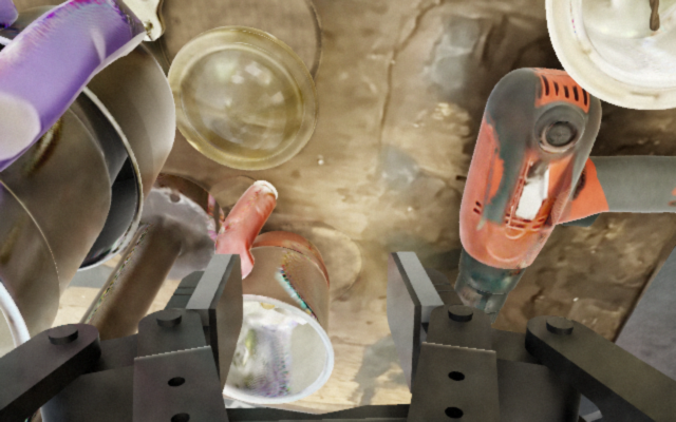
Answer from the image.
Between the surface at (602, 357) and the clear lid at (262, 108), the object deeper in the scene is the clear lid at (262, 108).
Seen from the camera, the surface at (48, 109) lies at a depth of 17.6 centimeters.
The surface at (237, 318) appears at a camera distance of 14.7 centimeters.
